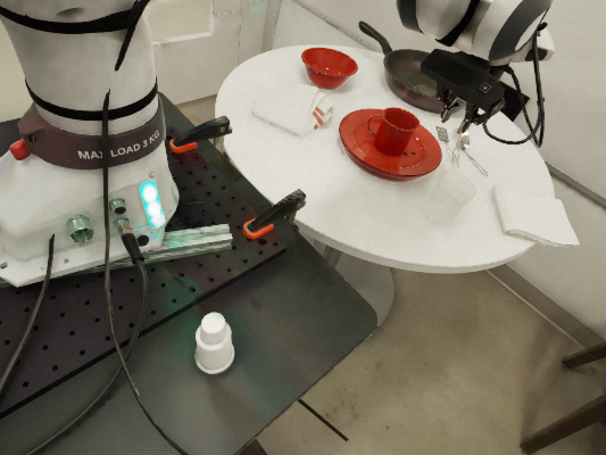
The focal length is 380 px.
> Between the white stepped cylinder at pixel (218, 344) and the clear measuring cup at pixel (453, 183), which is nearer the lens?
The white stepped cylinder
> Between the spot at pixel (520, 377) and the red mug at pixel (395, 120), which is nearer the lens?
The red mug at pixel (395, 120)
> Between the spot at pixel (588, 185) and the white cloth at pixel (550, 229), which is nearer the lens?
The white cloth at pixel (550, 229)
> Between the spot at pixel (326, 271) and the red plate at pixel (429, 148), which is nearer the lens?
The spot at pixel (326, 271)
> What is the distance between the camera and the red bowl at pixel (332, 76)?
~1029 mm
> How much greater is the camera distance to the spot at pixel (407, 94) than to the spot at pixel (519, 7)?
~646 mm
